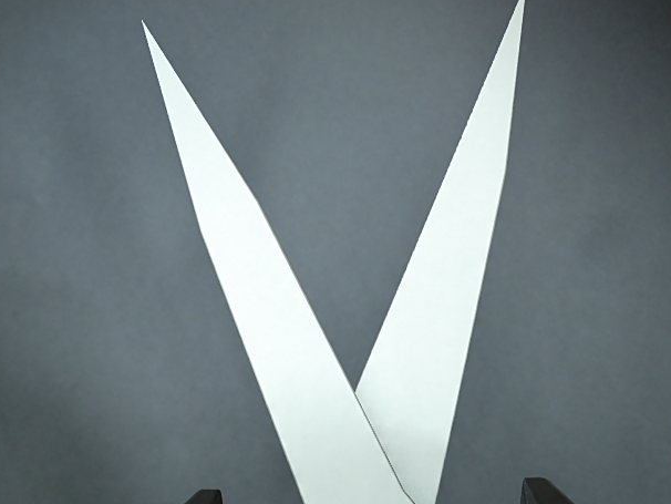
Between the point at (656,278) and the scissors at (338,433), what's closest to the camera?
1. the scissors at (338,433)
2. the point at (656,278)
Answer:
1. the scissors at (338,433)
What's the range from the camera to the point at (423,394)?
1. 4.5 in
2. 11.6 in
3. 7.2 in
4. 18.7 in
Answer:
1. 4.5 in
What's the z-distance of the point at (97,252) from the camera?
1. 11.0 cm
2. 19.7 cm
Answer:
2. 19.7 cm
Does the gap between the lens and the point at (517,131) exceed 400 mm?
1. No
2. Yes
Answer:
1. No
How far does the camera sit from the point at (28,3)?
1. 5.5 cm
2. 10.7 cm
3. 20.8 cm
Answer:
3. 20.8 cm
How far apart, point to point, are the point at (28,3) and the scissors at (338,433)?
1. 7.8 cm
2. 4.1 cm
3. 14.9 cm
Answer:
3. 14.9 cm
